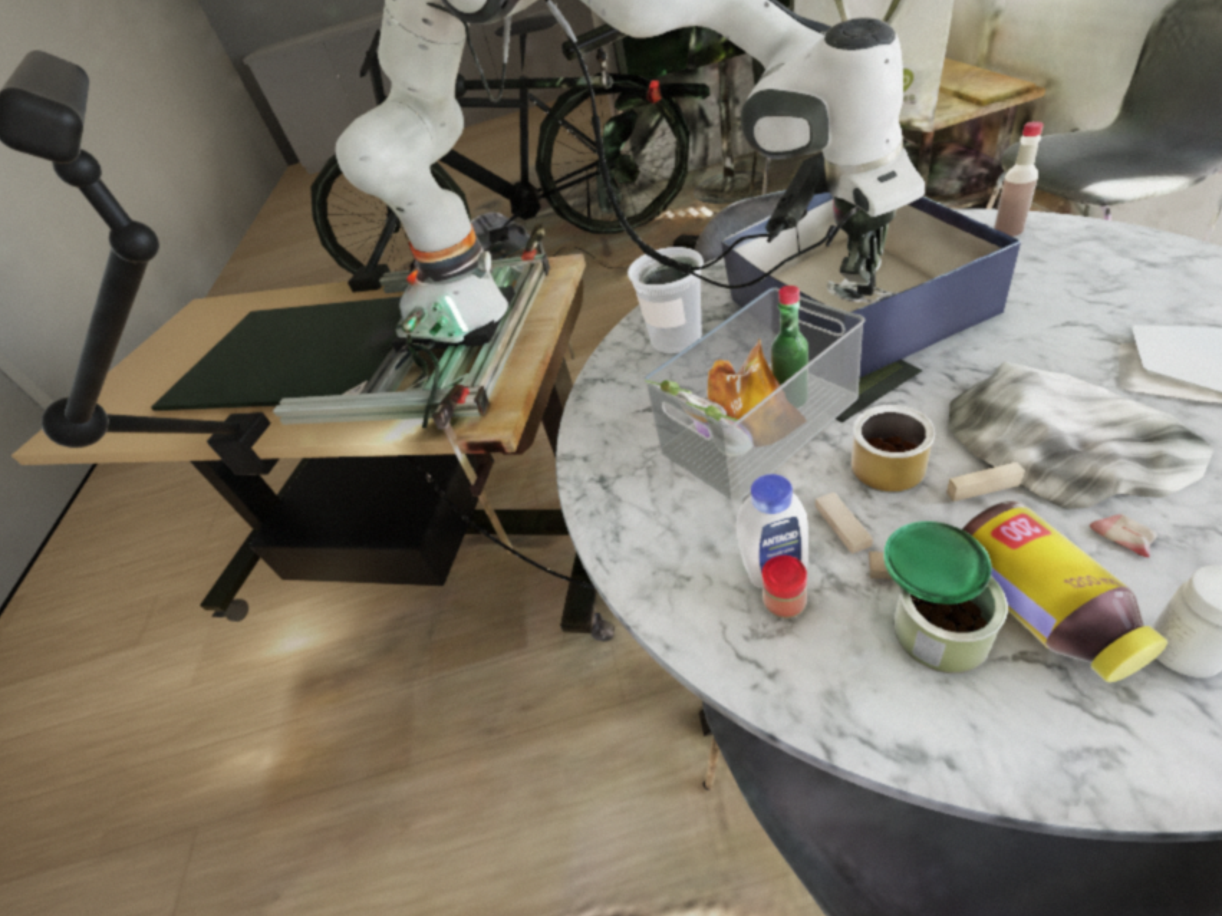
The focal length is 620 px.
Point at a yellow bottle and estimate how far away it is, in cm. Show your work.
Pixel: (1024, 556)
Endpoints: (1018, 620), (1076, 547)
Apparent size = √((1076 − 1018)² + (620 − 547)²) = 93 px
Actual size ≈ 8.2 cm
Depth = focal length × actual size / apparent size = 620 × 8.2 / 93 = 54.7 cm
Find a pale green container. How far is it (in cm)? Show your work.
Pixel: (934, 632)
Endpoints: (896, 634), (1005, 621)
Apparent size = √((1005 − 896)² + (634 − 621)²) = 110 px
Actual size ≈ 9.4 cm
Depth = focal length × actual size / apparent size = 620 × 9.4 / 110 = 53.0 cm
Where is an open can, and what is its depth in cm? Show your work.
Pixel: (898, 468)
Endpoints: (890, 493), (895, 405)
Apparent size = √((895 − 890)² + (493 − 405)²) = 88 px
Actual size ≈ 10.6 cm
Depth = focal length × actual size / apparent size = 620 × 10.6 / 88 = 74.7 cm
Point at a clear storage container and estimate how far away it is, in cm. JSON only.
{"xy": [810, 414], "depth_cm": 78.2}
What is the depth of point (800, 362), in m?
0.80
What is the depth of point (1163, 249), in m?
0.93
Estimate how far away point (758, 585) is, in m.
0.67
